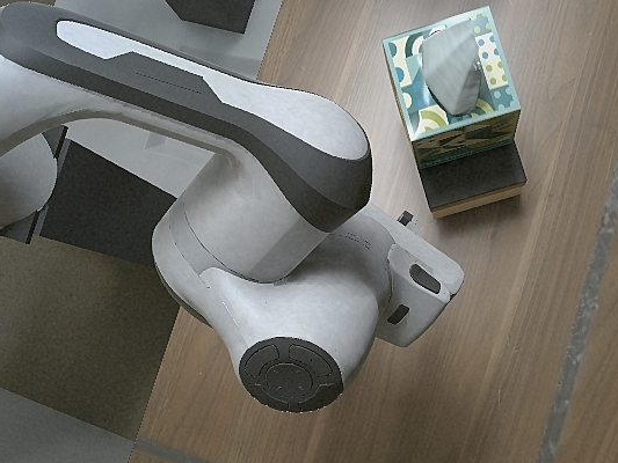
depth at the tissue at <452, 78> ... 783mm
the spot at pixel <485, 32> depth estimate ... 819mm
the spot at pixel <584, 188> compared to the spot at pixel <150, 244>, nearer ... The spot at pixel <584, 188>
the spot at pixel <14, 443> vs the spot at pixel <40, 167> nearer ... The spot at pixel <40, 167>
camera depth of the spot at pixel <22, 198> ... 1072mm
